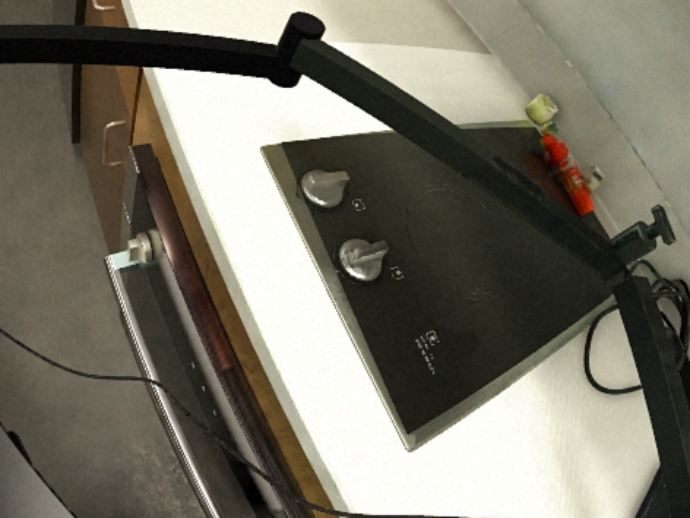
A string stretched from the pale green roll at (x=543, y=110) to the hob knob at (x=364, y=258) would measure 48.4 centimeters.
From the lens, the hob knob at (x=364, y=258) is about 41.0 centimeters away.
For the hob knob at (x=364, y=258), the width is 3.9 centimeters.
